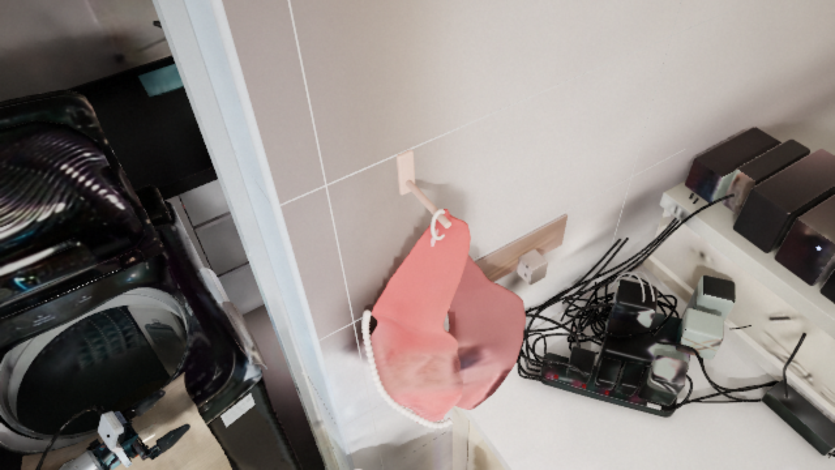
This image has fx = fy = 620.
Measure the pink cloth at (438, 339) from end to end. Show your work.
Physical span ≈ 26.5 cm
Edges: (391, 405), (485, 275)
Span in pixels = sqrt((485 - 391)^2 + (405 - 275)^2) = 160 px
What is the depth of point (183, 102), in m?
2.167
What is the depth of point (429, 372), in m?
1.005
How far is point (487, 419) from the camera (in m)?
1.260
